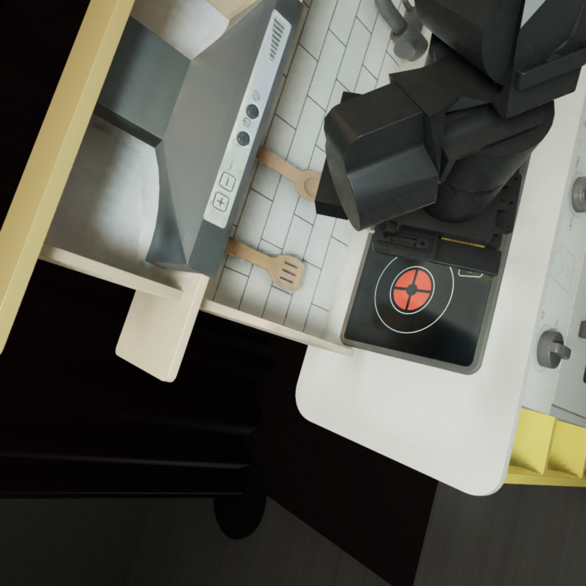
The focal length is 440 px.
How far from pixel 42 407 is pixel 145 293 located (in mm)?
808

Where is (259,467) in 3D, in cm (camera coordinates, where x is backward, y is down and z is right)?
(-141.1, 55.4, -10.6)

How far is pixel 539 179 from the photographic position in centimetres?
47.4

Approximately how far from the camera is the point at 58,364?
108.8 cm

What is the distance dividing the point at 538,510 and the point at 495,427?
1.919ft

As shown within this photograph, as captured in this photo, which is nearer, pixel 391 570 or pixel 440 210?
pixel 440 210

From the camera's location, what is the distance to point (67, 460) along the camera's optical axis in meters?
1.12

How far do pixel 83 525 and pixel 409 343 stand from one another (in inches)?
66.56

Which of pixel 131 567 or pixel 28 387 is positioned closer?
pixel 28 387

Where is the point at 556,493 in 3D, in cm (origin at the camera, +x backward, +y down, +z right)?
(-84.6, 38.0, 50.1)

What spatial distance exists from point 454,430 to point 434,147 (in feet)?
1.08

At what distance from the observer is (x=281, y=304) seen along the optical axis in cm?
57.8

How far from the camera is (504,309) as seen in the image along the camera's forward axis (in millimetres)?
460

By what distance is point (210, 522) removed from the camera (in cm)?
151.4

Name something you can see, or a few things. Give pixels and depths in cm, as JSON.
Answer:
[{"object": "wooden spoon", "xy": [311, 179], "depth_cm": 56.1}, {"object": "wooden slotted spatula", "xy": [276, 270], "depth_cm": 53.8}, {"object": "tap spout", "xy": [387, 11], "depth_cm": 60.4}]

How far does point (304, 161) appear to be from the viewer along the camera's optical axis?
1.903 feet

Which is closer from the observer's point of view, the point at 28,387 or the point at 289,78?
the point at 289,78

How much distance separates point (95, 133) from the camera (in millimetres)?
423
